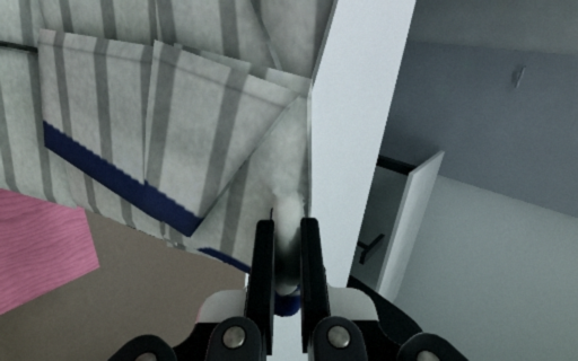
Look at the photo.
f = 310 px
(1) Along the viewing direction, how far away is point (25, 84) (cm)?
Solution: about 15.6 cm
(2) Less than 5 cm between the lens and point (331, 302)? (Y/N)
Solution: N
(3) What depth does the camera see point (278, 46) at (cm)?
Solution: about 10.6 cm
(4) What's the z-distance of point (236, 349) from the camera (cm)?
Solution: about 6.8 cm
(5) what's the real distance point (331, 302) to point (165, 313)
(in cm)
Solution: about 53.0 cm
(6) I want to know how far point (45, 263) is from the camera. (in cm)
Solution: about 25.7 cm
